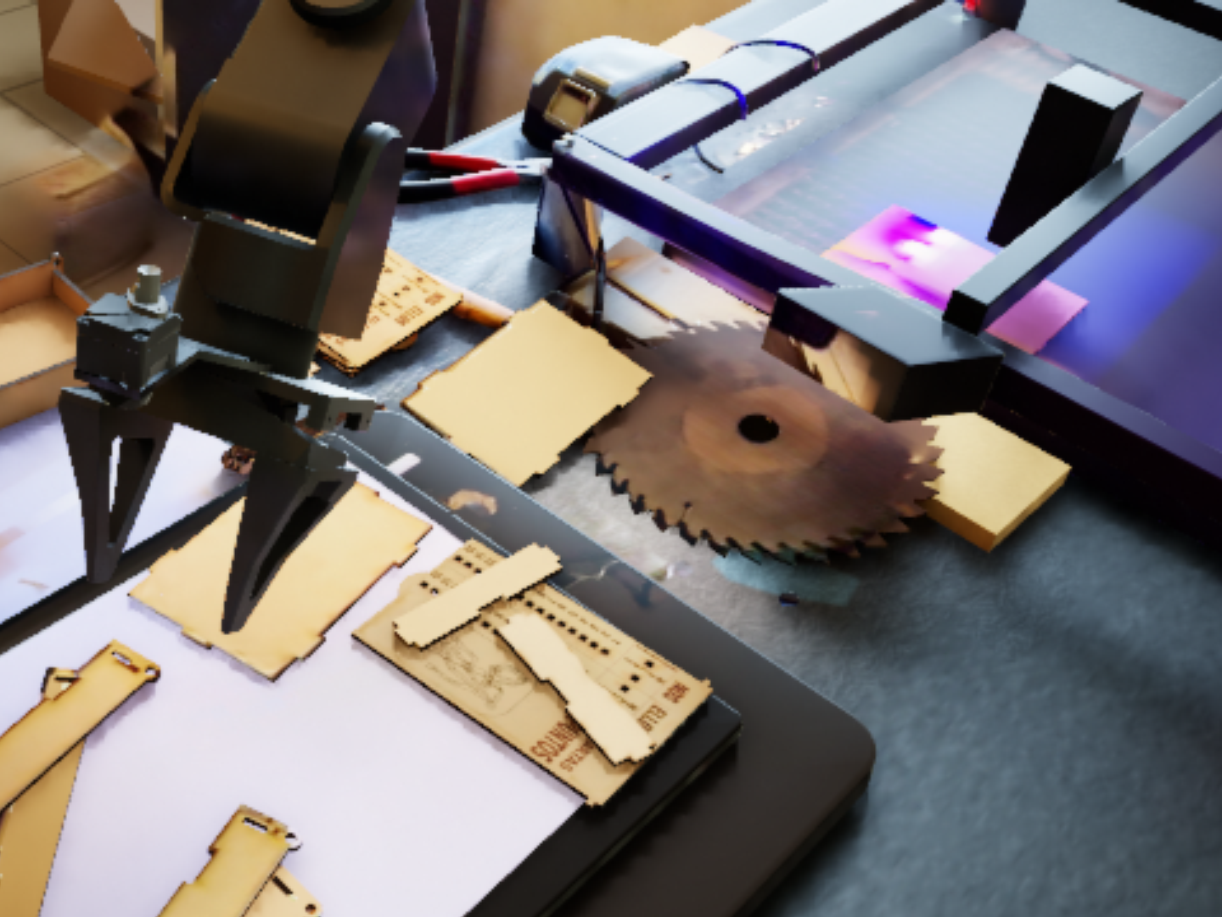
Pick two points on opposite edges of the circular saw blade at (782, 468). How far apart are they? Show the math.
Actual size ≈ 15.5 cm
Opposite edges: (646, 382), (883, 532)
Size in the image = √((883 - 646)² + (532 - 382)²) = 280 px
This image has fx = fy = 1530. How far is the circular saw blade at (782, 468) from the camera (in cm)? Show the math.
Distance from the camera = focal length × actual size / size in the image = 1530 × 15.5 / 280 = 84.7 cm
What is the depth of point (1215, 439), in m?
0.844
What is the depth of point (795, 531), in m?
0.776
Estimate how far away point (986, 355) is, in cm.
74.9
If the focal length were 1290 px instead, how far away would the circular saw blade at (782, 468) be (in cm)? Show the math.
Distance from the camera = focal length × actual size / size in the image = 1290 × 15.5 / 280 = 71.4 cm
